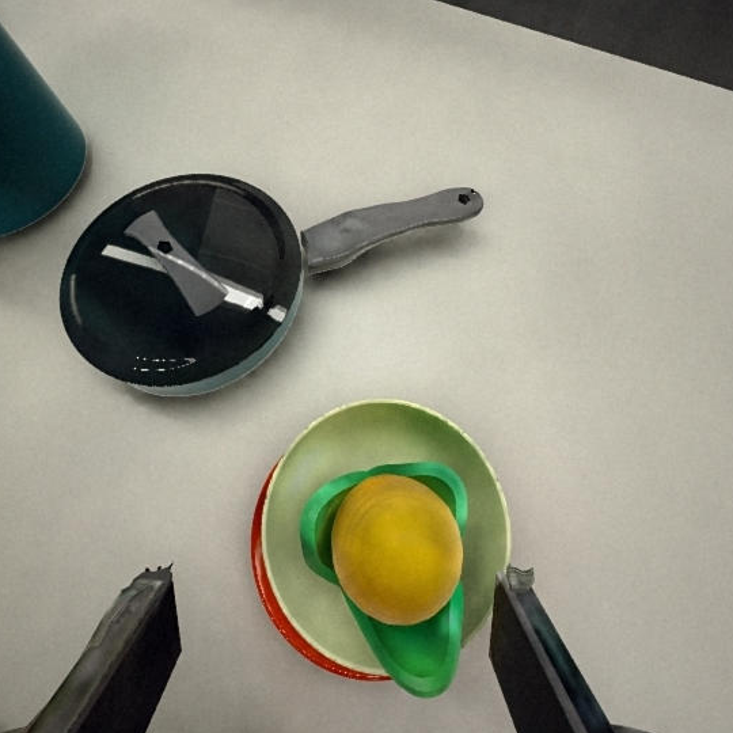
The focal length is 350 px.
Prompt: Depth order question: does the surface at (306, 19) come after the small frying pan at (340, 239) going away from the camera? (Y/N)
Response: Y

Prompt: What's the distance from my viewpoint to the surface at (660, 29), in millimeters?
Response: 568 mm

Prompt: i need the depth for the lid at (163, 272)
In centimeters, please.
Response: 15.2 cm

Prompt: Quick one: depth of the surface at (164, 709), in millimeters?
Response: 143 mm

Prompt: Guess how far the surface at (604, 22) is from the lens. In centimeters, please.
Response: 57.7 cm

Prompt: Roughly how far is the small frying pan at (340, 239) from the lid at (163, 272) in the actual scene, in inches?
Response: 3.3 in

